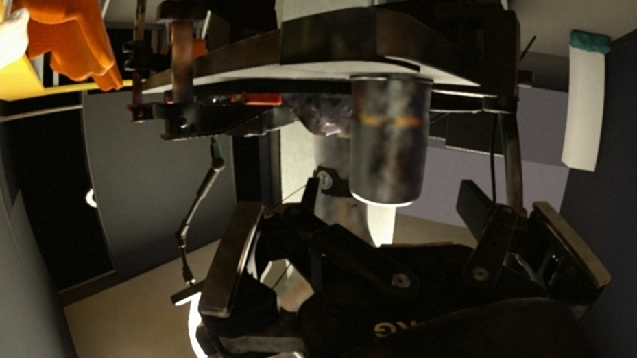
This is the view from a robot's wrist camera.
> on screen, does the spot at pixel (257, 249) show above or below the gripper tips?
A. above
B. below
B
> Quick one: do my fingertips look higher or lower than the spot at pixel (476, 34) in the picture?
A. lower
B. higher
A
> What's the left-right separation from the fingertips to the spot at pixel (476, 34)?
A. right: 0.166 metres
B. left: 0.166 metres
A
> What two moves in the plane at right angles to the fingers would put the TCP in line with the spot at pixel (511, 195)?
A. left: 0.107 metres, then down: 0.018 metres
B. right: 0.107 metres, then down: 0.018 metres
B
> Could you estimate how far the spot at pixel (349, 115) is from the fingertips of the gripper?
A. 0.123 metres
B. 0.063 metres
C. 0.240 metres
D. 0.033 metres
A
